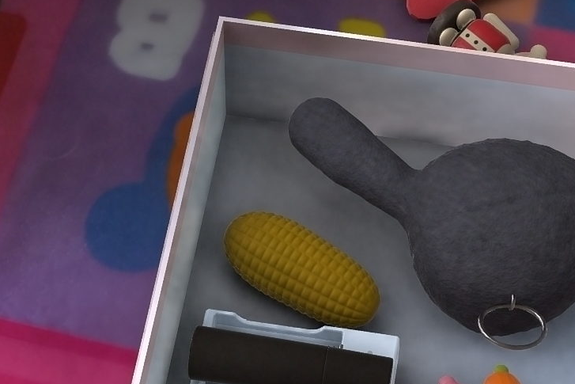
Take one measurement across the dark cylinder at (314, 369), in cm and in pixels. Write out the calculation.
Actual span ≈ 7.5 cm
Edges: (189, 351), (390, 380)
Span in the image = √((390 - 189)² + (380 - 351)²) = 203 px
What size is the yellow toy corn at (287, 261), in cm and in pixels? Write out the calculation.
Actual span ≈ 6.7 cm
Edges: (228, 226), (375, 315)
Span in the image = √((375 - 228)² + (315 - 226)²) = 172 px
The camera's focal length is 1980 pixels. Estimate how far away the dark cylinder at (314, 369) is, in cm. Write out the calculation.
Distance = focal length · actual span / span in the image = 1980 · 7.5 / 203 = 73.2 cm
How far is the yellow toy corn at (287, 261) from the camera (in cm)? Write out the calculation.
Distance = focal length · actual span / span in the image = 1980 · 6.7 / 172 = 77.1 cm
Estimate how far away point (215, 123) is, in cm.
80.7
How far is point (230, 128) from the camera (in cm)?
83.4
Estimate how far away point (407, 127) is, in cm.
82.0
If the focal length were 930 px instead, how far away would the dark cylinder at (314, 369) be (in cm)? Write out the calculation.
Distance = focal length · actual span / span in the image = 930 · 7.5 / 203 = 34.4 cm
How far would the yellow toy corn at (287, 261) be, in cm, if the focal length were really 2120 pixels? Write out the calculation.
Distance = focal length · actual span / span in the image = 2120 · 6.7 / 172 = 82.6 cm
